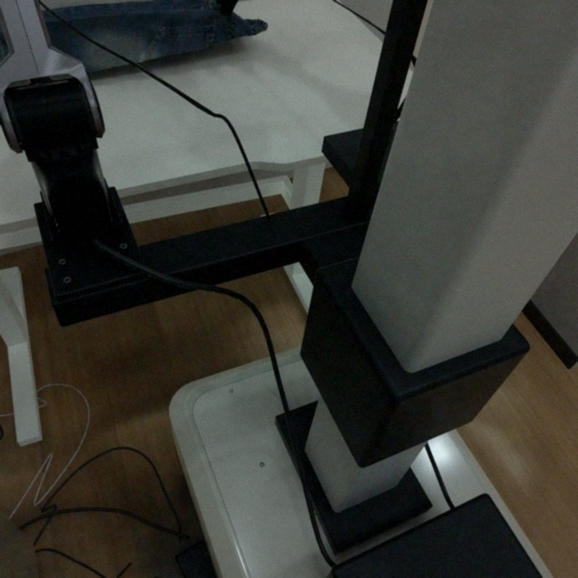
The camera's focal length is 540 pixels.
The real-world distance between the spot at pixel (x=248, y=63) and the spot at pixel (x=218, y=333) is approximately 0.8 m.
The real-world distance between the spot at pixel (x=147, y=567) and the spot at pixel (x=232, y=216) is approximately 1.1 m.
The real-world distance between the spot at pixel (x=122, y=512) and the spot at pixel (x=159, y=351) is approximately 0.4 m.
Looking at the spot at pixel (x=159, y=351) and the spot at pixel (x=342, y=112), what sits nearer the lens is the spot at pixel (x=342, y=112).
